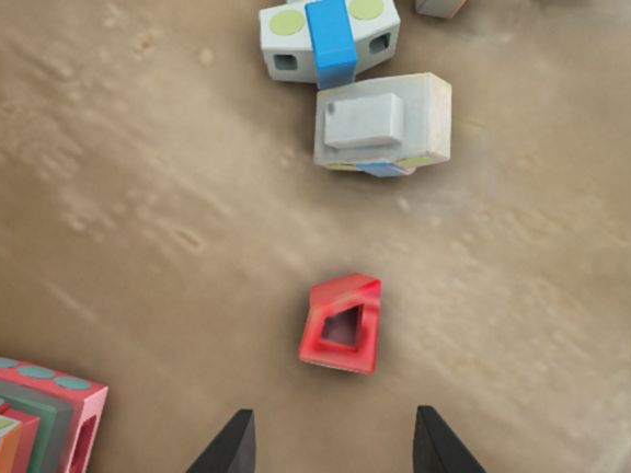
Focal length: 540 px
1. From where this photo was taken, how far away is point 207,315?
About 161 mm.
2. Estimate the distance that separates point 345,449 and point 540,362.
roughly 62 mm
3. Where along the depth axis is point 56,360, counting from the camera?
The depth is 162 mm.
